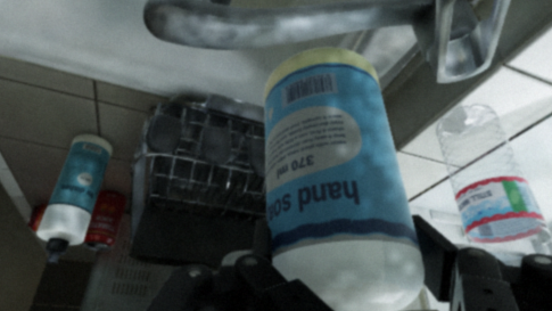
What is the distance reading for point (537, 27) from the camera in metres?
0.306

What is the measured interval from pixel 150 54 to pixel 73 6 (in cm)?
12.2

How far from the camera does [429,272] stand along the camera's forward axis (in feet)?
0.437

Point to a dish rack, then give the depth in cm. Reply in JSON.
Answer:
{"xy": [165, 142], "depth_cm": 37.0}

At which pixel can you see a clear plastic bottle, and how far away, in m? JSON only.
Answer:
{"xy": [497, 214], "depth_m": 0.297}

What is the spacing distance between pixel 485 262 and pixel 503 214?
22.7cm

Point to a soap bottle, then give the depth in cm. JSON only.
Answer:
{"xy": [83, 165], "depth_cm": 51.9}

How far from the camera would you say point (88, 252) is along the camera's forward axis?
107.2cm

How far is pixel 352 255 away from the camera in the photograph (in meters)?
0.116

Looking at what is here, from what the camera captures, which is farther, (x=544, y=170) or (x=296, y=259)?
(x=544, y=170)

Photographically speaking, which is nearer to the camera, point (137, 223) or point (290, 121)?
point (290, 121)

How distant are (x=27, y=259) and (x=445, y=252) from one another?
137.5 cm

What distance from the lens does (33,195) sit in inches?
29.09

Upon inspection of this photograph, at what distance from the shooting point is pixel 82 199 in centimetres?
49.5

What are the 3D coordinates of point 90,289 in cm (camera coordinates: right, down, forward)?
(-38.8, 28.0, 66.8)

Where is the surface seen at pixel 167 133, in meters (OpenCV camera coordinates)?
(-0.125, -0.024, 0.380)

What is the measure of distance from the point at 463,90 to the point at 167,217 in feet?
1.791

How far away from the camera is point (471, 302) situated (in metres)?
0.084

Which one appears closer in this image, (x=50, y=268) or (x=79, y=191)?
(x=79, y=191)

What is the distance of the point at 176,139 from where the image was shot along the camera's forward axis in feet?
1.243
